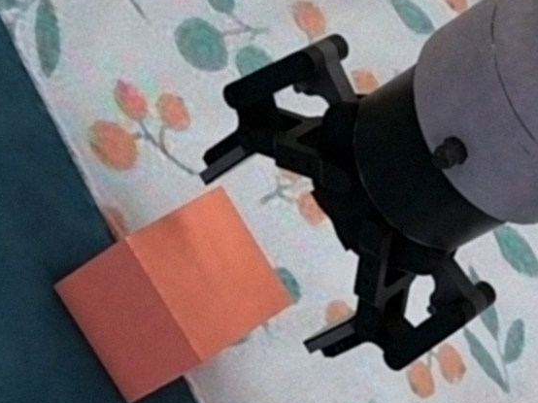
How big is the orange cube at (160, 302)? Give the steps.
True size ~ 9.7 cm
Opposite edges: (92, 346), (256, 241)
Size in the image = sqrt((256 - 92)**2 + (346 - 241)**2) = 195 px
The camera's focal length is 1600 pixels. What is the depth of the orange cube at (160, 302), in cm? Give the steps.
Depth = focal length * true size / size in the image = 1600 * 9.7 / 195 = 79.6 cm
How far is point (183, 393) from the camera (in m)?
0.83
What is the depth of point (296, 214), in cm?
92.5
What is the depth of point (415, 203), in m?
0.64
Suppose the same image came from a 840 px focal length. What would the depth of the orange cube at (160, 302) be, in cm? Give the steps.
Depth = focal length * true size / size in the image = 840 * 9.7 / 195 = 41.8 cm
